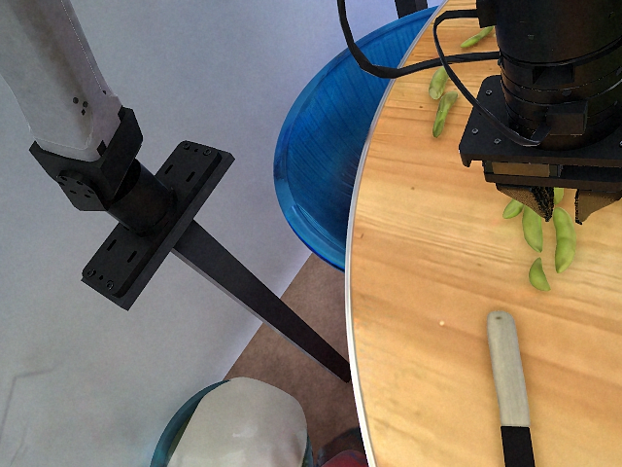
In this image, the depth of the covered tub near column 169, row 430 is roughly 1057 mm.
In the comparison between the surface at column 439, row 113 and the surface at column 392, row 28, the closer to the camera is the surface at column 439, row 113.
From where the picture was taken, the surface at column 505, row 395 is about 297 mm away.
For the surface at column 158, row 464 versus the small knife near column 519, row 455, closer to the camera is the small knife near column 519, row 455.
